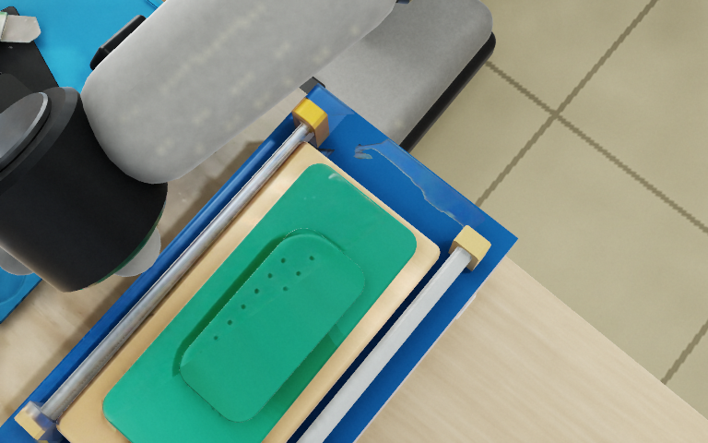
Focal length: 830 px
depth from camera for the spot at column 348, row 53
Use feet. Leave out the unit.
4.3
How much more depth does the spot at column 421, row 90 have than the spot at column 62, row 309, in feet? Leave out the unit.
2.5
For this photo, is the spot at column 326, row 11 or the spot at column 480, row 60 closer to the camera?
spot at column 326, row 11
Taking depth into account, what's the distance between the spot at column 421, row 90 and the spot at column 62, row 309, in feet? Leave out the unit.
2.8
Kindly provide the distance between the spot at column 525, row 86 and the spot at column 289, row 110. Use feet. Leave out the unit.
3.3
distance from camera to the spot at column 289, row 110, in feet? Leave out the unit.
1.9
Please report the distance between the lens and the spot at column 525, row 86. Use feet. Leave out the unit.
5.0
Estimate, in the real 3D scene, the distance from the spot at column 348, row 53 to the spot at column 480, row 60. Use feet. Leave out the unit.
0.8
